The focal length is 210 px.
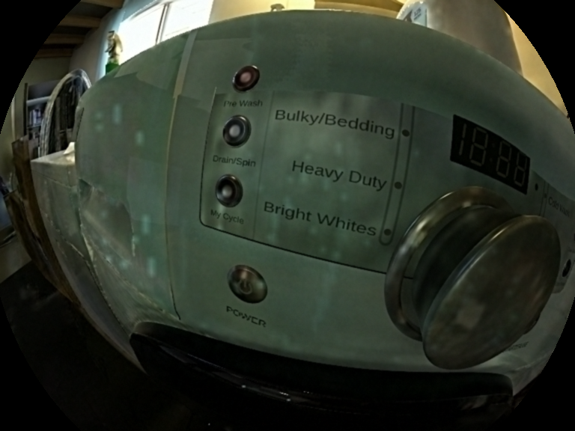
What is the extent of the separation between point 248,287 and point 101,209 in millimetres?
168

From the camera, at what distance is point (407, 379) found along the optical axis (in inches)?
2.44

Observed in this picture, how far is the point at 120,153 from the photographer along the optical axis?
8.7 centimetres

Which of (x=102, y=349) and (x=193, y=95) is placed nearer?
(x=193, y=95)

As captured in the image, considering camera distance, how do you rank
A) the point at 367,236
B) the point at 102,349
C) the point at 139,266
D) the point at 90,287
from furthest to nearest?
the point at 102,349 → the point at 90,287 → the point at 139,266 → the point at 367,236

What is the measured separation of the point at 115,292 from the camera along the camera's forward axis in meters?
0.148

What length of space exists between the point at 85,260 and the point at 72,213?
11.7cm

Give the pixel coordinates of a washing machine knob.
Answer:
[463, 284]

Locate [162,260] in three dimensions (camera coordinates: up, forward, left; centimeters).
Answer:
(-2.2, 8.9, 6.2)

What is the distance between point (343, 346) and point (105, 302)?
52.9 centimetres

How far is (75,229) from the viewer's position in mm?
233

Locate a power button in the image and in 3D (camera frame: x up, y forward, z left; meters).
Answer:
(256, 292), at (-0.029, 0.072, 0.012)

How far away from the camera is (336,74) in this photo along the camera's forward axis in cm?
5.0

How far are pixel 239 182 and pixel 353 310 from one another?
0.058 m

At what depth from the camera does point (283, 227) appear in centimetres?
6.4

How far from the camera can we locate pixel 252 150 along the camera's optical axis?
0.062 m

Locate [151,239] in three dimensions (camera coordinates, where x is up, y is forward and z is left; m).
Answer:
(-0.012, 0.089, 0.069)

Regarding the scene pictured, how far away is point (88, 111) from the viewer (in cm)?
10.1

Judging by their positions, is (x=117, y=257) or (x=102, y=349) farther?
(x=102, y=349)
